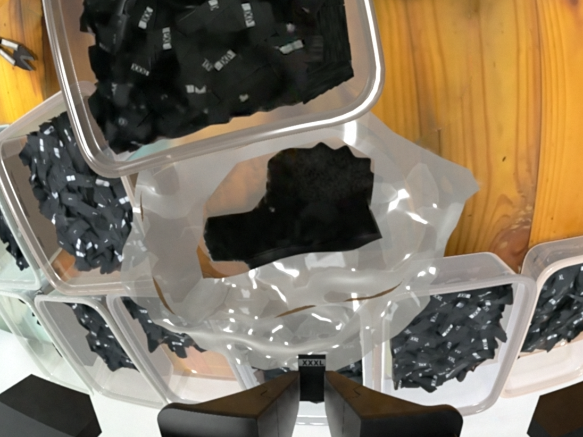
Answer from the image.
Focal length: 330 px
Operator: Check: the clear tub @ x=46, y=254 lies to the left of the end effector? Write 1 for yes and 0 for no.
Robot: 1
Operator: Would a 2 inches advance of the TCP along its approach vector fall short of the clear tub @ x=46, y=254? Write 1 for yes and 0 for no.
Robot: 1
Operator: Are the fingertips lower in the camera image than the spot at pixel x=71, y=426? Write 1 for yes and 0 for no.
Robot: 0
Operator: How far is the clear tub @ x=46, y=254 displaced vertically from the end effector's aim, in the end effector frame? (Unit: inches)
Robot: 1.1 inches up
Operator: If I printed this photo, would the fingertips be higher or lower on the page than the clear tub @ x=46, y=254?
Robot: lower
